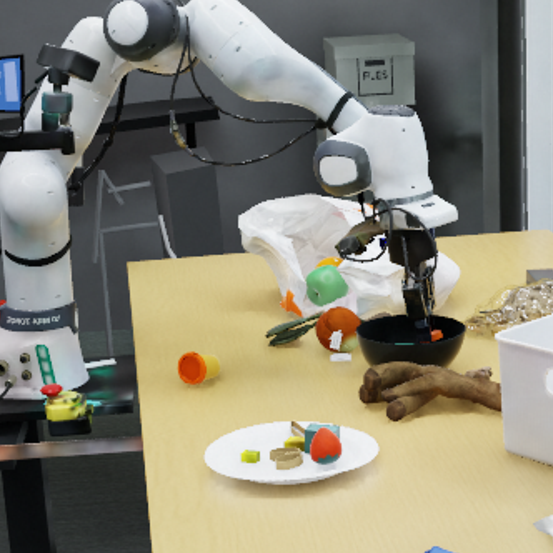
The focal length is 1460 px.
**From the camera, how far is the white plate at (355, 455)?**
~1.90 m.

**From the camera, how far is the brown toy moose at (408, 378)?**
~2.09 m.

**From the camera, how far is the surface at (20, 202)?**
~2.29 m.

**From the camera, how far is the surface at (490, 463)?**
~1.86 m.

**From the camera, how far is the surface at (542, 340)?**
~1.92 m.

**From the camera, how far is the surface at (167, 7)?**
~2.27 m.

